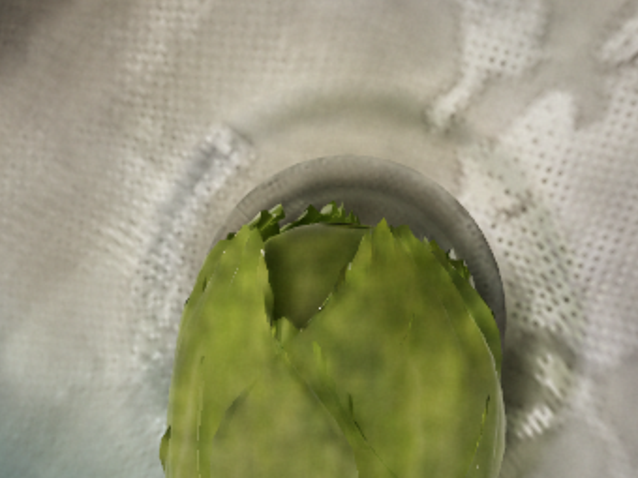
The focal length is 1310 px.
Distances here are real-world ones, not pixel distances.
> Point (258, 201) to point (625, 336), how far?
Approximately 9.1 cm.
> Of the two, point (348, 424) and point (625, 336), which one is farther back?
Point (625, 336).
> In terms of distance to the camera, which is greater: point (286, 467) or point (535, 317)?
Point (535, 317).
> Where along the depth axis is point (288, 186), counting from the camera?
Approximately 31.2 cm.
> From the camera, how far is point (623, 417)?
Approximately 28.6 cm.
